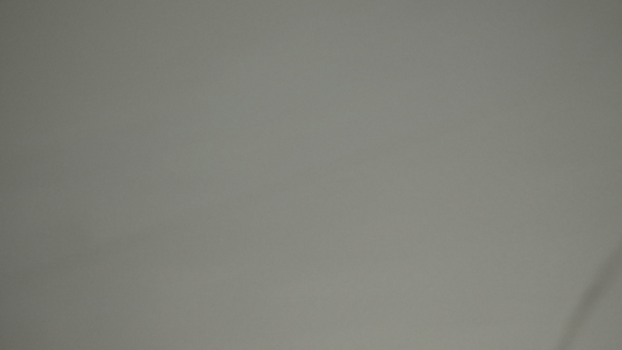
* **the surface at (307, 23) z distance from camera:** 40.0 centimetres
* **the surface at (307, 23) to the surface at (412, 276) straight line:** 11.2 centimetres
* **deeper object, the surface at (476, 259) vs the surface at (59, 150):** the surface at (476, 259)
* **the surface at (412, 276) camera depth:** 49.9 centimetres
